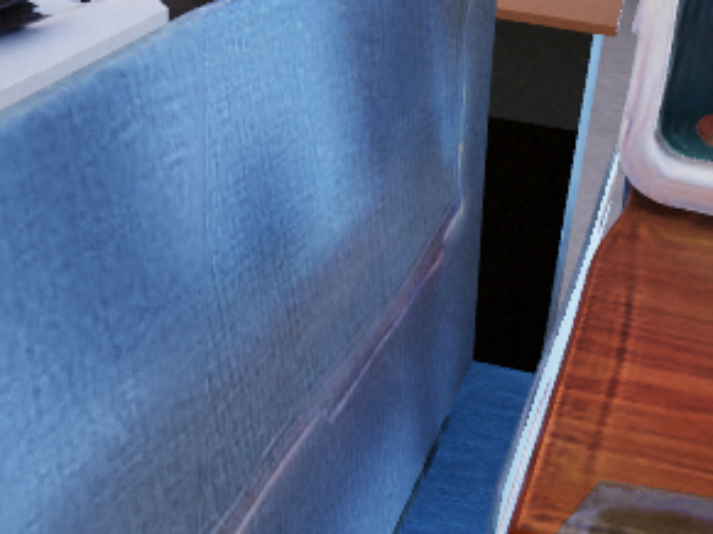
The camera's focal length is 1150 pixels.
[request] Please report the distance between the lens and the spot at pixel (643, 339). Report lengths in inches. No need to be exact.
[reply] 20 inches.
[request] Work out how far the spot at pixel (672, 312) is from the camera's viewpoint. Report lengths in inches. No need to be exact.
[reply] 21 inches.
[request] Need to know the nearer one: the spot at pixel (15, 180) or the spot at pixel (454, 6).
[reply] The spot at pixel (15, 180).
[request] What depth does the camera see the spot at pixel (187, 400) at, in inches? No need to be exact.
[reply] 20 inches.
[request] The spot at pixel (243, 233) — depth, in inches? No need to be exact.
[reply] 22 inches.
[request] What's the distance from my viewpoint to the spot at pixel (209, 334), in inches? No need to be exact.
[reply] 20 inches.
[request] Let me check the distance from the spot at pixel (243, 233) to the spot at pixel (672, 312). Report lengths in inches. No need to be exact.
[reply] 8 inches.
